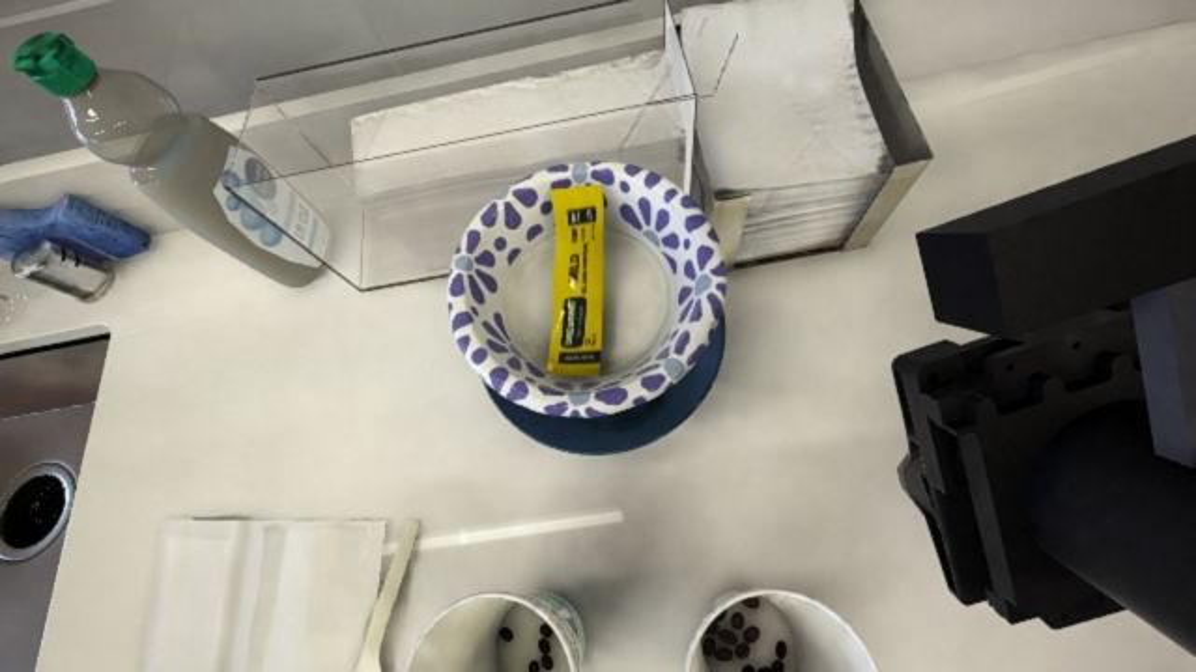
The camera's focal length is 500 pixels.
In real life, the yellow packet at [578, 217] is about 11 cm long.
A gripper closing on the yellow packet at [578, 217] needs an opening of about 3 cm.
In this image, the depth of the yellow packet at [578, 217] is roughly 29 cm.
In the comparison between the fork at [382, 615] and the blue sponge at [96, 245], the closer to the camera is the fork.
